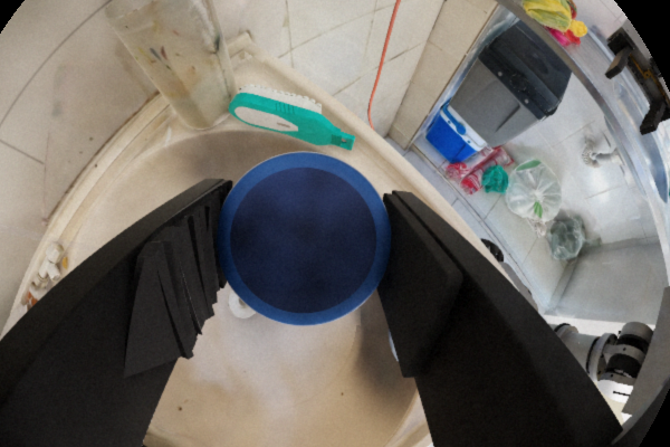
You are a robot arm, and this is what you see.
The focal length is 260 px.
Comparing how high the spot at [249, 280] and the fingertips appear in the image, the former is lower.
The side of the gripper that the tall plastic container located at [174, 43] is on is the left.
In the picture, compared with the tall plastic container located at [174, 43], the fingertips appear lower.
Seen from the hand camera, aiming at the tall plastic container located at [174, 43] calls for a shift up.
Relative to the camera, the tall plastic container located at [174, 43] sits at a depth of 0.137 m.
